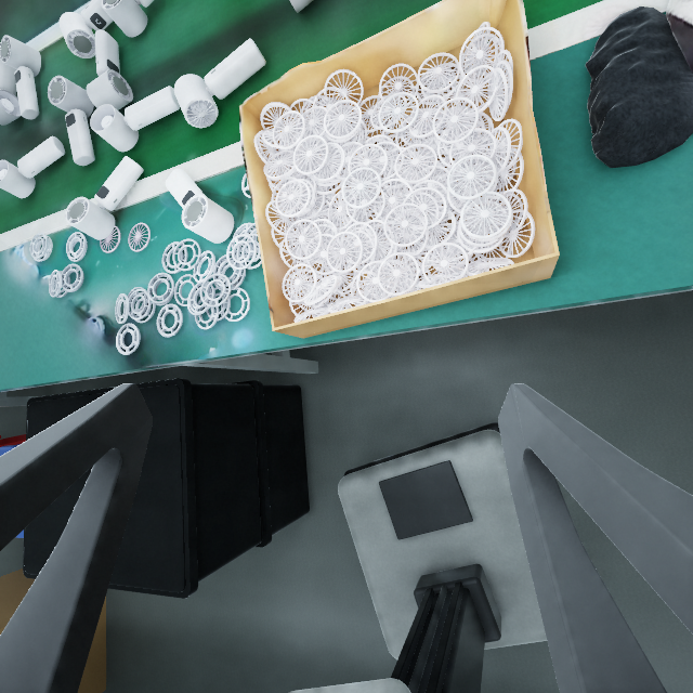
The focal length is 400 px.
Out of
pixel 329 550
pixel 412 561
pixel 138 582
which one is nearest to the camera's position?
pixel 138 582

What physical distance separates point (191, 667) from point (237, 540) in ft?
2.924

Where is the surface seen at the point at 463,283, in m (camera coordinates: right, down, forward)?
(0.120, -0.065, 0.405)

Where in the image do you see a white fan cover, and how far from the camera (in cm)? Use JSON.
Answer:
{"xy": [400, 109], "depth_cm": 49.0}

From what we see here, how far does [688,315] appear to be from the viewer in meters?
0.990

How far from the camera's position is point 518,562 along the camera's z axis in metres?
0.906

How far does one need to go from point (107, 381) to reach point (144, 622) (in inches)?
38.59

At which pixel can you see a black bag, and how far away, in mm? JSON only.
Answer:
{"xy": [620, 107], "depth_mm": 389}

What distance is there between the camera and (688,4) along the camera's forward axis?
38.9 centimetres

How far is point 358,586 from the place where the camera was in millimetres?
1240

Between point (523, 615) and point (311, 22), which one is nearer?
point (311, 22)

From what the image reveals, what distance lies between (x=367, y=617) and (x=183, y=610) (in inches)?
29.12

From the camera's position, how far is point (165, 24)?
731 mm

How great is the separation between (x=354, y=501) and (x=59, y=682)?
105.9 cm

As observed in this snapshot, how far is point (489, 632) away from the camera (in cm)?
83.9

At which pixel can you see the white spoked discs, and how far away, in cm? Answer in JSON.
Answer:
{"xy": [361, 211], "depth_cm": 49.8}

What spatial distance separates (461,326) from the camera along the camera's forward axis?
119.6 centimetres

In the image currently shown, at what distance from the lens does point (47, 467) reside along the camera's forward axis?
2.64 inches

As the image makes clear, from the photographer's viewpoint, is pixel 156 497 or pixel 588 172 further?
pixel 156 497

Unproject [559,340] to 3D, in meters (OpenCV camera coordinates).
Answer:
(0.588, -0.016, 1.093)
